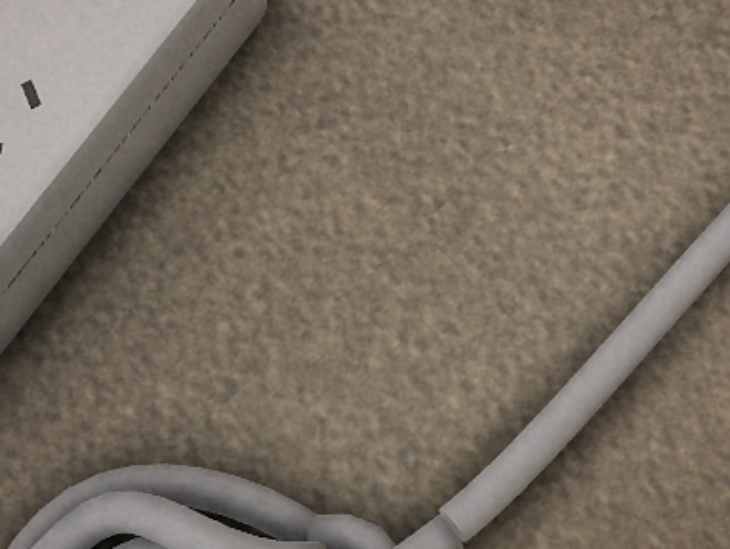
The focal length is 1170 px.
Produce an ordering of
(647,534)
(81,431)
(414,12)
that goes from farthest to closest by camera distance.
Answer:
1. (414,12)
2. (81,431)
3. (647,534)

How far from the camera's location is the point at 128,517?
21.8 cm

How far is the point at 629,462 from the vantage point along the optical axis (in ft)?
0.741

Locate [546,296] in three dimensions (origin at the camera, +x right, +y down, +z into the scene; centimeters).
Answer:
(3.7, 0.5, 23.9)

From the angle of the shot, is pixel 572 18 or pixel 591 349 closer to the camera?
pixel 591 349

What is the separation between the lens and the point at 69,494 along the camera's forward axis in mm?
232

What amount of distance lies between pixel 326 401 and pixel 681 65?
0.345 ft

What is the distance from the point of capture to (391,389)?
23.7 cm

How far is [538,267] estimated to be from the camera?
0.241 meters

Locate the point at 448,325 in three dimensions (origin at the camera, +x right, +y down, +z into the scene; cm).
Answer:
(1.7, 1.0, 24.0)

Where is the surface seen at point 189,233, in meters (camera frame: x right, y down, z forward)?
(-0.038, -0.009, 0.255)

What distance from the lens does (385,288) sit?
24.4 centimetres

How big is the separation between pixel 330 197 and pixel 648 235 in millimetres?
68

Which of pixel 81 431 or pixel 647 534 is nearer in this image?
pixel 647 534

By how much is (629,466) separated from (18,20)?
0.152 meters

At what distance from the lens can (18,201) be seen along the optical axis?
0.229 meters

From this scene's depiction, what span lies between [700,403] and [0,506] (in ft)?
0.468

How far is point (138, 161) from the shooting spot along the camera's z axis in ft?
0.828

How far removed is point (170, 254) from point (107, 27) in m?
0.049

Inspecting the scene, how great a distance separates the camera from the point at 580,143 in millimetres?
249

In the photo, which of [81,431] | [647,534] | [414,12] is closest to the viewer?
[647,534]

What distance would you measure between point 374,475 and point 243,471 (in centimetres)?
2.7
